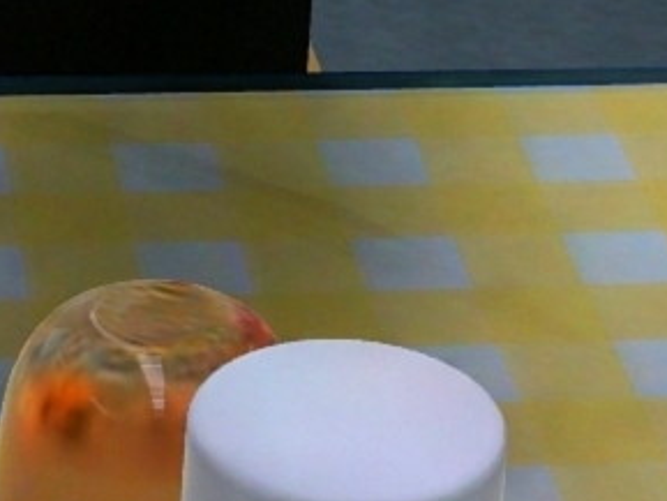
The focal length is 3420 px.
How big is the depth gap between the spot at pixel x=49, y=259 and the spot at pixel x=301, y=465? My estimate is 20.2 inches.
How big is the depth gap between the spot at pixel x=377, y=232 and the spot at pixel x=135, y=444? My estimate is 7.1 inches.
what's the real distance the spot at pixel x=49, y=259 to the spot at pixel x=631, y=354 Looks like 5.7 inches.
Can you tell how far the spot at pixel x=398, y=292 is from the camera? It's about 33.1 inches away.
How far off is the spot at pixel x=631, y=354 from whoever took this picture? It's roughly 32.3 inches from the lens.
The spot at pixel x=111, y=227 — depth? Looks like 34.0 inches.
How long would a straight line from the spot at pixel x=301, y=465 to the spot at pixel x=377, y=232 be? Roughly 21.2 inches.
